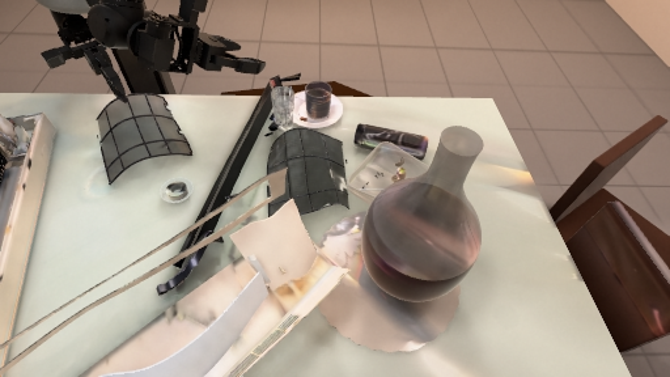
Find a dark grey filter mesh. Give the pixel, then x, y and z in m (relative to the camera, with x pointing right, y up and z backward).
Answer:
(144,138), at (-0.538, 0.142, -1.067)

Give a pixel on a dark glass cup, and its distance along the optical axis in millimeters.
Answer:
(316, 101), 1159 millimeters

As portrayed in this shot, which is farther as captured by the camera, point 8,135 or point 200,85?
point 200,85

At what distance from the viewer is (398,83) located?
2622 mm

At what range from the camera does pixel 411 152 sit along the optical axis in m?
1.092

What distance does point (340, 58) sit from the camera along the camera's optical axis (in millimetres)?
2770

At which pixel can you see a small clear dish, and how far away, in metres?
(190, 187), 1.024 metres

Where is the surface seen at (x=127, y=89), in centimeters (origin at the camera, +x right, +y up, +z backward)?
(-133.5, 63.6, -242.8)

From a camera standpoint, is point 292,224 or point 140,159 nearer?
point 292,224

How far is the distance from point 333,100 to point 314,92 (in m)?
0.089

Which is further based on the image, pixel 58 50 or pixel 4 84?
pixel 4 84

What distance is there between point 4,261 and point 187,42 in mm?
608

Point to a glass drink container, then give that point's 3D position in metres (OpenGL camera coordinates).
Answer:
(437, 253), at (0.185, -0.117, -0.681)

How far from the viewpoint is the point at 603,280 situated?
101.1 cm

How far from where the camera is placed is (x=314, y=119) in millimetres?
1220

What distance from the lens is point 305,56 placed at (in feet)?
9.045

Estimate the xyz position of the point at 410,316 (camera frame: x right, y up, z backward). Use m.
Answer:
(0.168, -0.285, -0.843)

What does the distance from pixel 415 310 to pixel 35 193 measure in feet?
3.245

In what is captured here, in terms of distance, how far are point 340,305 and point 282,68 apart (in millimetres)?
2152

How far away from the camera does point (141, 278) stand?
2.365 ft

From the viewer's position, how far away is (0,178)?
0.944 m
